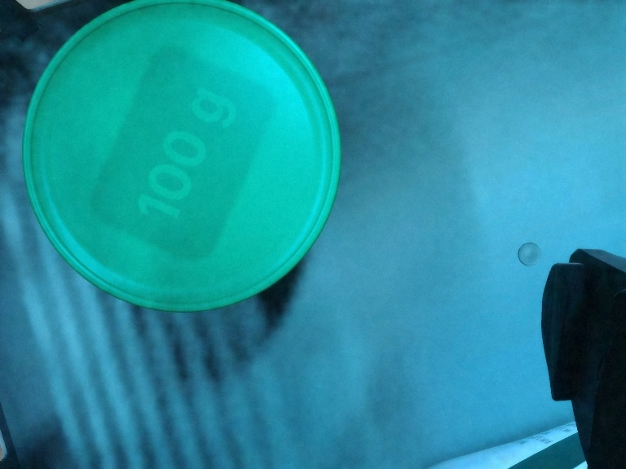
[INFO] distance camera to pixel (143, 164): 14 centimetres
[INFO] distance camera to pixel (180, 436): 23 centimetres
[INFO] depth of pixel (314, 186): 14 centimetres
[INFO] pixel (356, 69) distance from viewpoint: 22 centimetres
[INFO] pixel (73, 155) vs pixel (4, 330) nearer camera: Pixel (73, 155)
